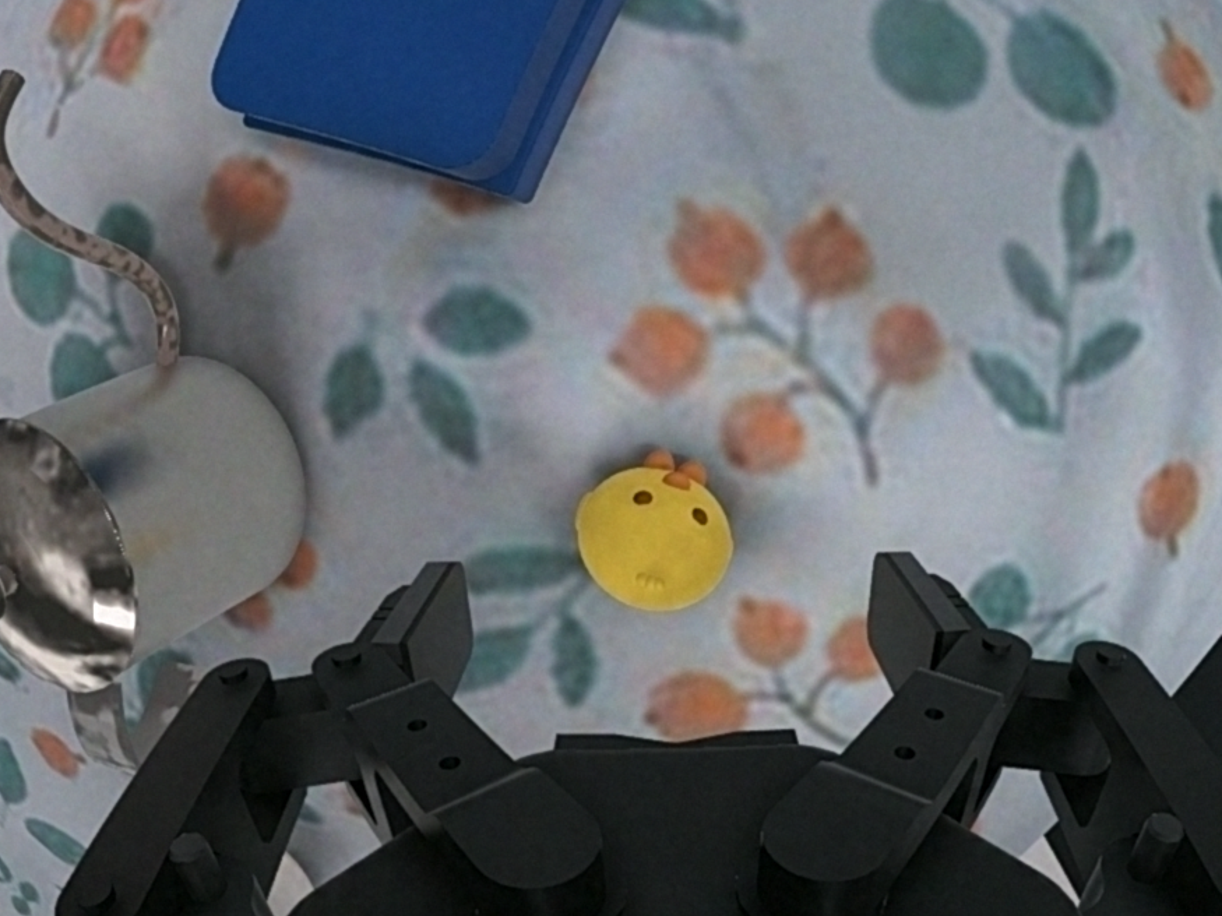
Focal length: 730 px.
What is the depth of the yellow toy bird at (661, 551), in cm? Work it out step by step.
True span ≈ 3.4 cm
Edges: (622, 472), (688, 604)
Span in pixels = √((688 − 622)² + (604 − 472)²) = 148 px
Depth = focal length × true span ÷ span in pixels = 730 × 3.4 ÷ 148 = 16.8 cm
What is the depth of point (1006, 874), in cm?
6.2
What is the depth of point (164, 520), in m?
0.131
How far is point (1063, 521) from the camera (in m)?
0.187
